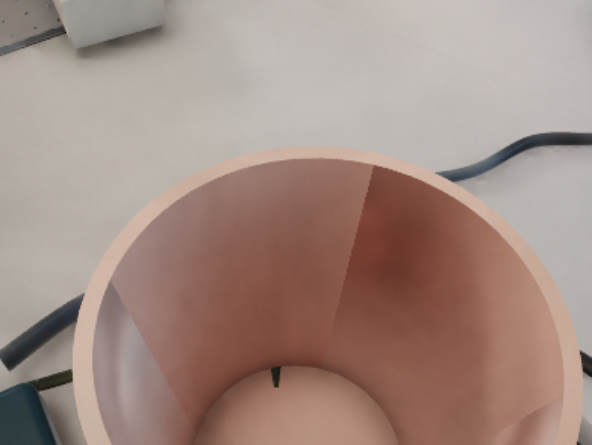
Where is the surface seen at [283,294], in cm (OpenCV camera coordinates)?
(-0.3, 1.6, 15.4)

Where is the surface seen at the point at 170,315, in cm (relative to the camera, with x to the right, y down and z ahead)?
(-2.4, 1.7, 13.2)

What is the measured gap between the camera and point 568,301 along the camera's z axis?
0.647 ft

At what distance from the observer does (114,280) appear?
0.109 meters

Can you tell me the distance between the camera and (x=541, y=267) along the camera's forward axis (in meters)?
0.114

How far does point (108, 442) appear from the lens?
0.093m

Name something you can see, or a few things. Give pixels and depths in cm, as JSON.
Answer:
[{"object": "cup", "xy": [435, 388], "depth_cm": 14.8}]

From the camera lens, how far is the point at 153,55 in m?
0.240

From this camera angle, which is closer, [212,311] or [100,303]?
[100,303]

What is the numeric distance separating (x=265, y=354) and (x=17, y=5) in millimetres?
156

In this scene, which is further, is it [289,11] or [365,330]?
[289,11]

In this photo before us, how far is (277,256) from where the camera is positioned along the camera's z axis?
0.143 m

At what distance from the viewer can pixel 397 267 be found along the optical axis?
5.52 inches

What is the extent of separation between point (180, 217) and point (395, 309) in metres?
0.053

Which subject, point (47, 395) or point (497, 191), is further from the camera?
point (497, 191)

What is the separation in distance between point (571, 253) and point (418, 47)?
89mm

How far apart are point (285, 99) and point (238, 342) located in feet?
0.322

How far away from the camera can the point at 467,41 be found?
0.825 feet
